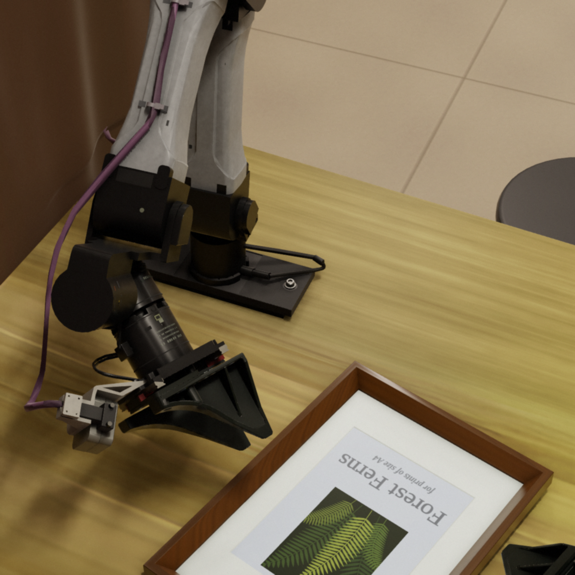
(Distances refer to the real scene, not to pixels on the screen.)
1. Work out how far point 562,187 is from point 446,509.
around 0.95 m
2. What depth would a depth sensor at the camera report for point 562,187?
around 2.06 m
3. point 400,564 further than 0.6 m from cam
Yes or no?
yes
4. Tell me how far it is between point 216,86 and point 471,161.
around 1.67 m
